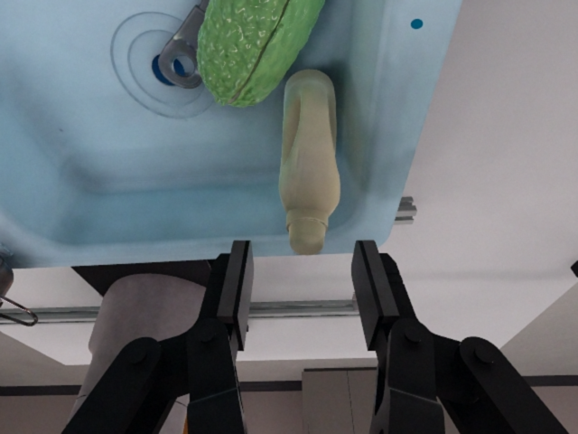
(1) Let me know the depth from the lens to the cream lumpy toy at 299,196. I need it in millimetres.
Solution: 139 millimetres.
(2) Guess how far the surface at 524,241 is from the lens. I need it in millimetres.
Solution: 355 millimetres.
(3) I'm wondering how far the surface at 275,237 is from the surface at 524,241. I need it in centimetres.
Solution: 31.9 centimetres.
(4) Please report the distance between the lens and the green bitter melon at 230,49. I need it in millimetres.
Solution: 133 millimetres.
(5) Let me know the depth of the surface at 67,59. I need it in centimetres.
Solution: 17.3 centimetres.
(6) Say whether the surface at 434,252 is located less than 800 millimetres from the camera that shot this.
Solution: Yes.
